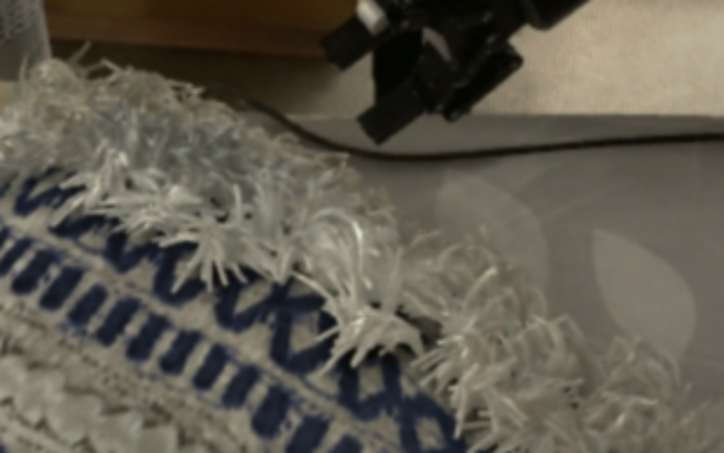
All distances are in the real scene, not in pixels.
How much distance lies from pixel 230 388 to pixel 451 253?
0.503 ft

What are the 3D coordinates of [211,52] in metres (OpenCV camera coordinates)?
(-0.191, -0.221, 2.293)

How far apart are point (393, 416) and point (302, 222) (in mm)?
122

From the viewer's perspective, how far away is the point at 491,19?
3.412 ft

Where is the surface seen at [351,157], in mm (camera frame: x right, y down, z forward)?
(-7, -47, 1228)

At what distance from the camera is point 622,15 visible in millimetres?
2344

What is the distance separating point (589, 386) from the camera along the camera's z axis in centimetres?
92.6

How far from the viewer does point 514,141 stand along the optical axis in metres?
1.24

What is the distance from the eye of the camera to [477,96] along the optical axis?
1093 mm

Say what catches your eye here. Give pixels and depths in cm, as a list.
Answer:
- cream shaggy pillow (181, 430): 87.6 cm

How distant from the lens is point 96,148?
1.01 meters

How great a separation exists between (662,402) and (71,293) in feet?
1.02

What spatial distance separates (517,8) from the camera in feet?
3.43

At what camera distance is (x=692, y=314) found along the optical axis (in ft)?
3.72

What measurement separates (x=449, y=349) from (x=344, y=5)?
52.02 inches
